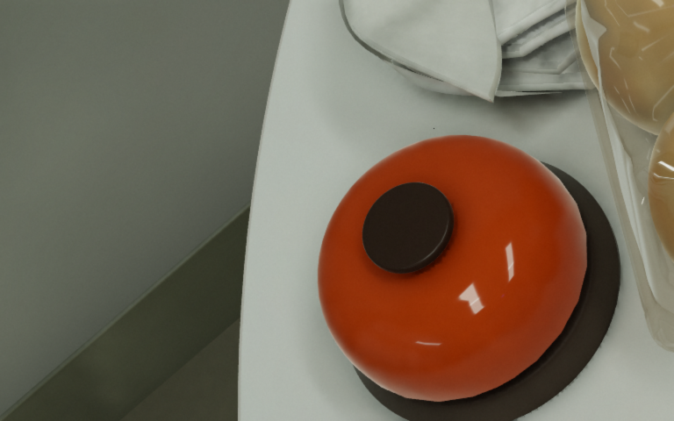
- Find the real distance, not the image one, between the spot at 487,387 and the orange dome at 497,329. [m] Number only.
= 0.02
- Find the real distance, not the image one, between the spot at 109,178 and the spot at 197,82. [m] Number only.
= 0.09
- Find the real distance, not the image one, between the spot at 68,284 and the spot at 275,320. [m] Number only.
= 0.86
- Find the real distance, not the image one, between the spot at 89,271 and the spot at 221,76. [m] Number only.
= 0.17
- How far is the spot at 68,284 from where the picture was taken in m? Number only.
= 1.39
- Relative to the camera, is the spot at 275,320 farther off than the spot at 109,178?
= no
